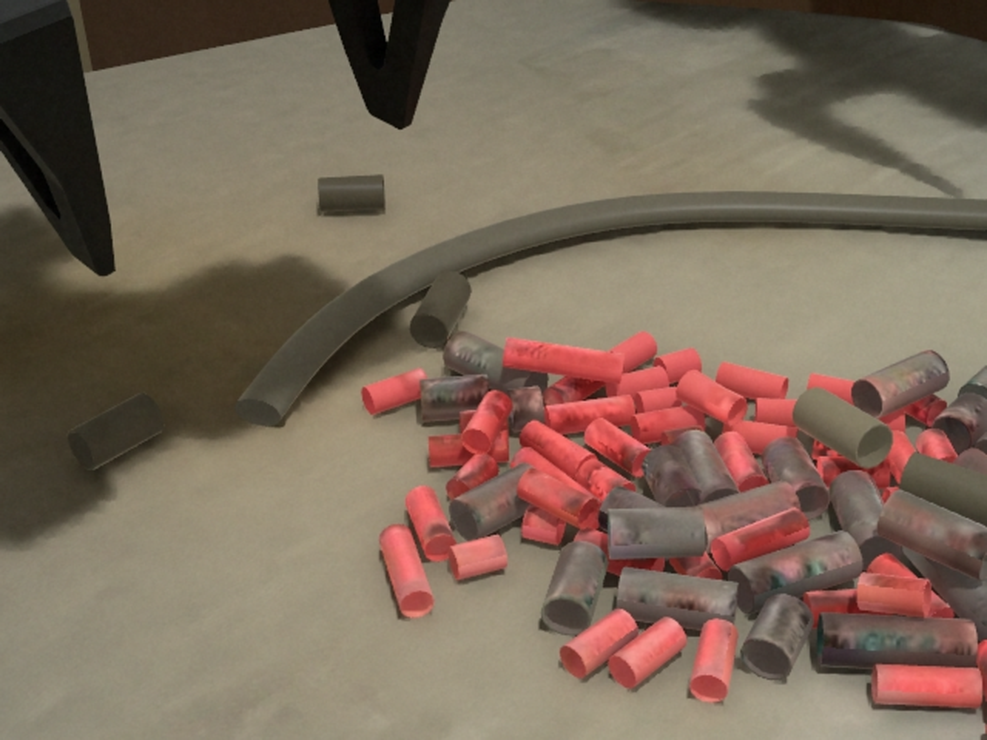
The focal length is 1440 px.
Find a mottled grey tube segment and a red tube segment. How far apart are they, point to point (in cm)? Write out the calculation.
Mottled grey tube segment: pixel (688, 603), depth ≈ 31.4 cm
Red tube segment: pixel (577, 652), depth ≈ 30.4 cm
Gap across the image ≈ 2.6 cm
Depth gap = 31.4 − 30.4 = 1.0 cm
Straight-line distance = √(gap across the image² + depth gap²) = √(2.6² + 1.0²) = 2.8 cm
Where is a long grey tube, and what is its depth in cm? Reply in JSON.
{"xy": [944, 211], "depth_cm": 46.5}
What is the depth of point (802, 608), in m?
0.31
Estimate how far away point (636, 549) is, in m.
0.32
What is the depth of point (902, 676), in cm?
29.6
